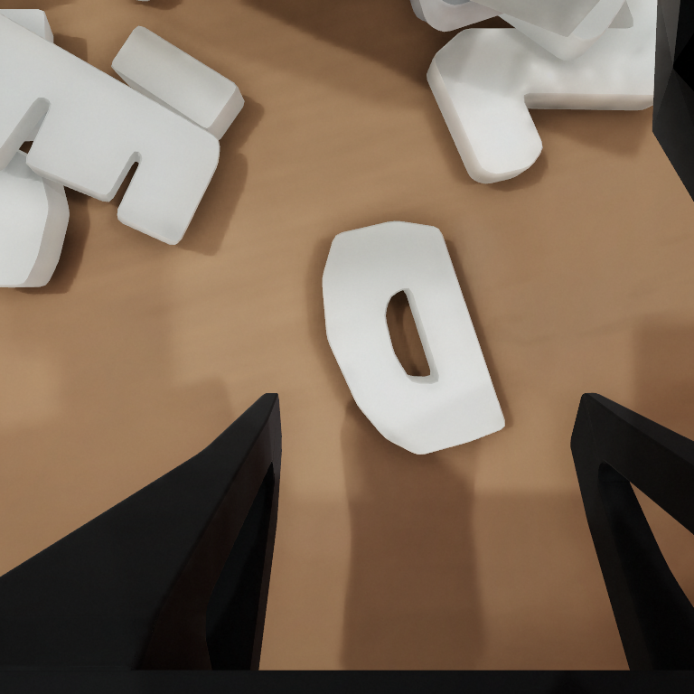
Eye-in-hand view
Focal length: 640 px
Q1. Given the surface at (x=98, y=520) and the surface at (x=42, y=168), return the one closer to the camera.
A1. The surface at (x=98, y=520).

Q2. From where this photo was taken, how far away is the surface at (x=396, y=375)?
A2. ~159mm.

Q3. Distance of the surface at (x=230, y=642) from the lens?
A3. ~105mm.

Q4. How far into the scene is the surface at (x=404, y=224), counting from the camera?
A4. ~156mm.

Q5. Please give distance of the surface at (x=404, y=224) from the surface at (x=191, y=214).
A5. ~52mm.

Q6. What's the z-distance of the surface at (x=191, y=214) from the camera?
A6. ~154mm.

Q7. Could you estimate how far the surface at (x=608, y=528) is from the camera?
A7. ~117mm.

